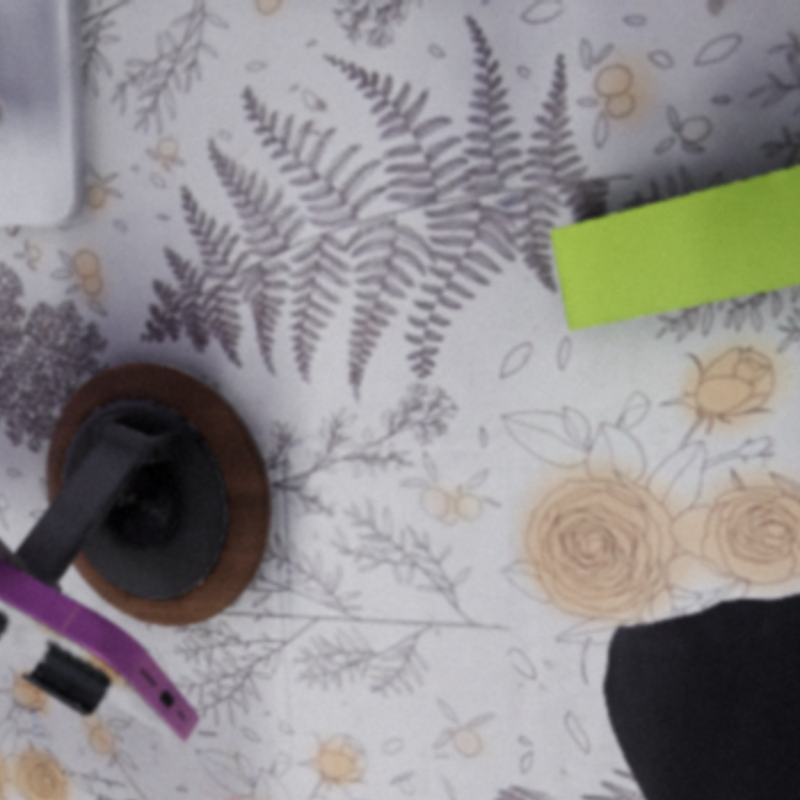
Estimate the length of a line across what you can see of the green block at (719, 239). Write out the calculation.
True size ≈ 2.5 cm
Edges: (709, 189), (731, 296)
Size in the image = √((731 − 709)² + (296 − 189)²) = 109 px
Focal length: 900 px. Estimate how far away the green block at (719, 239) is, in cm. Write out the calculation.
Depth = focal length × true size / size in the image = 900 × 2.5 / 109 = 20.6 cm
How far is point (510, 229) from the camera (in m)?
0.252
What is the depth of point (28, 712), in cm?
37.5
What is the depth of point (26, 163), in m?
0.317
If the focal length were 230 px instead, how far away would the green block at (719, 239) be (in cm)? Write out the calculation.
Depth = focal length × true size / size in the image = 230 × 2.5 / 109 = 5.3 cm
